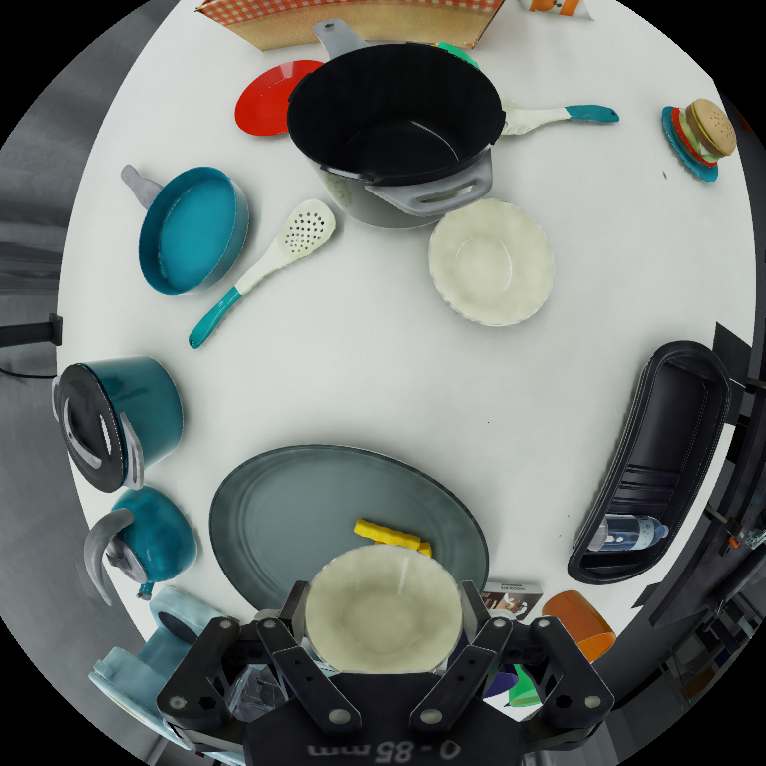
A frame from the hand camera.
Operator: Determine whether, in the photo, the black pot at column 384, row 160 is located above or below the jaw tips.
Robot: above
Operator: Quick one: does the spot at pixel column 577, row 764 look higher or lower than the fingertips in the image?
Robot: lower
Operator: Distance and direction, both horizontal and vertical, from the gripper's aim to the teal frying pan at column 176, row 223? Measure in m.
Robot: 0.193 to the left, 0.267 up
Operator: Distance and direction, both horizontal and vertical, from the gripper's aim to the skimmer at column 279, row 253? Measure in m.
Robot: 0.079 to the left, 0.217 up
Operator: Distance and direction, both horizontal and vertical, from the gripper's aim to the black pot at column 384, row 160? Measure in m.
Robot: 0.001 to the right, 0.284 up
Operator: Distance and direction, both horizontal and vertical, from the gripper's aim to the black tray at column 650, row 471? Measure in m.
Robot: 0.263 to the right, 0.033 up
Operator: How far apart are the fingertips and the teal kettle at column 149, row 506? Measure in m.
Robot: 0.267
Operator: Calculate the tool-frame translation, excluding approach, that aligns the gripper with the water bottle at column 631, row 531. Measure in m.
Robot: 0.230 to the right, 0.019 down
